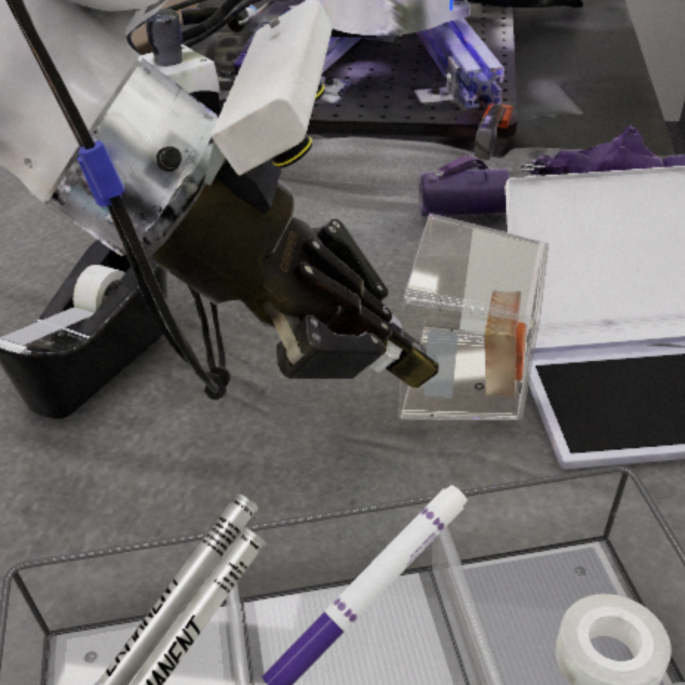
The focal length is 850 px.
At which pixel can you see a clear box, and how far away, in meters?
[468,284], 0.499 meters

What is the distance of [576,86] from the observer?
1003 millimetres

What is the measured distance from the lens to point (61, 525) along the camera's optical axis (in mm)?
513

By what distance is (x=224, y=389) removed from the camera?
440 millimetres

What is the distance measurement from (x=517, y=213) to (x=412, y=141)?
0.869ft

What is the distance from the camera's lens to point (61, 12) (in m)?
0.404

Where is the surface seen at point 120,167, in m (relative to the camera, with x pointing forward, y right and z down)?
(0.406, -0.103, -0.081)

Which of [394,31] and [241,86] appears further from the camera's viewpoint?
[394,31]

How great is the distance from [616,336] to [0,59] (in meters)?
0.451

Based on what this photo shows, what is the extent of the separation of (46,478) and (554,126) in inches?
25.30

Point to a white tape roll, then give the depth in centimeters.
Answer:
[588,673], 40.2 centimeters

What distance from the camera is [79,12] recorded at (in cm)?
41.6

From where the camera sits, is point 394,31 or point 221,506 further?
point 394,31

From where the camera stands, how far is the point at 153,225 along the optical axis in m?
0.435

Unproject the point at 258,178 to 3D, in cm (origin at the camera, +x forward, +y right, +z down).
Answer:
(43.1, -4.2, -8.1)

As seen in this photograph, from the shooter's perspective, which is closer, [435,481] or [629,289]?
[435,481]

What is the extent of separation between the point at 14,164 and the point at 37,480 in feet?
0.721

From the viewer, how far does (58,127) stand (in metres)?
0.398

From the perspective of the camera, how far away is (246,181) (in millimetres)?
426
